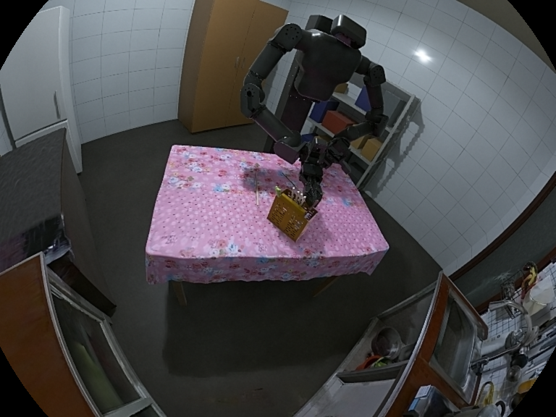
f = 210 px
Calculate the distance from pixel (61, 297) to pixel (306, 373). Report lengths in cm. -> around 136.6 cm
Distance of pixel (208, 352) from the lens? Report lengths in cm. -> around 100.5 cm
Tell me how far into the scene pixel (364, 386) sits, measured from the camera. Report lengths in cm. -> around 79.3 cm
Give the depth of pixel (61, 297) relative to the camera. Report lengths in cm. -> around 46.4 cm
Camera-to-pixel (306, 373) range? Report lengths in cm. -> around 106.4 cm
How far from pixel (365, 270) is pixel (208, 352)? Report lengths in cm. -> around 101.0 cm
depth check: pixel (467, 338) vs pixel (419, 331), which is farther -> pixel (419, 331)
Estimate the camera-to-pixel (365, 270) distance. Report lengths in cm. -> around 102.9 cm
